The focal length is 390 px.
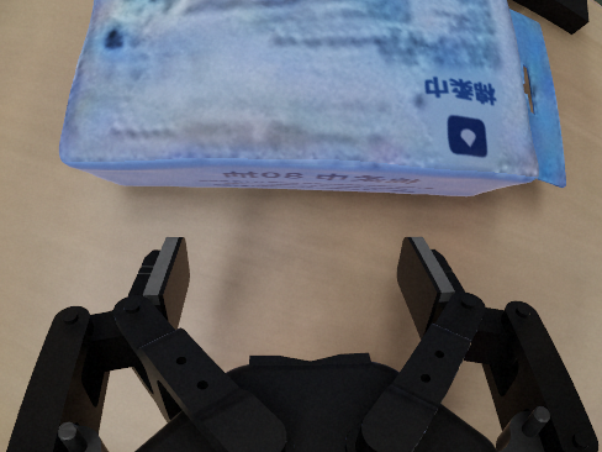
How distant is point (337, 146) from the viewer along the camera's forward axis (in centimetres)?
15.2

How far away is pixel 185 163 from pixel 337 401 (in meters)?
0.11

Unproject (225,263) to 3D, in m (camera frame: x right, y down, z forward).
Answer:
(-0.042, 0.021, 0.215)

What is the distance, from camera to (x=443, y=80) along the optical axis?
0.15 metres

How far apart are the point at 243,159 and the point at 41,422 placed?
0.12 metres

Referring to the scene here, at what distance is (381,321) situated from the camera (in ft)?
0.72

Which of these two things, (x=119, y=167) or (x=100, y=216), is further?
(x=100, y=216)

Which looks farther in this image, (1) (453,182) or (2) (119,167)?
(1) (453,182)

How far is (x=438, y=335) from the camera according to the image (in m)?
0.10

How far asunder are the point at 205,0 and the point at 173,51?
2.9 centimetres

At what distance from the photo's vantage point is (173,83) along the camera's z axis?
0.486ft

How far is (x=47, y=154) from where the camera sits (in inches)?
8.26

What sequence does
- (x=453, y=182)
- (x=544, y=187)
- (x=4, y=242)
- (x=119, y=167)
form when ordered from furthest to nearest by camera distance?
(x=544, y=187), (x=4, y=242), (x=453, y=182), (x=119, y=167)

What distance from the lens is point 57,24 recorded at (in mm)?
215

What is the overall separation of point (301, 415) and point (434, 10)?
0.17m

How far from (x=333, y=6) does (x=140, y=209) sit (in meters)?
0.15

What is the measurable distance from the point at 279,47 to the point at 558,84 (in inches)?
8.82

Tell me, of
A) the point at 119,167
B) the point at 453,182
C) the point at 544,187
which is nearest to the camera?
the point at 119,167

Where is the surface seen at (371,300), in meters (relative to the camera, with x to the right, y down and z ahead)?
(0.041, 0.042, 0.219)

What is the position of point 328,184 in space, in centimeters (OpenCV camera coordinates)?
(1.4, -2.0, 19.3)

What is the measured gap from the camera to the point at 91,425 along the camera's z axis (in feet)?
0.28

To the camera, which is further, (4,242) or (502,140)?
(4,242)

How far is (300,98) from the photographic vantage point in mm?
152
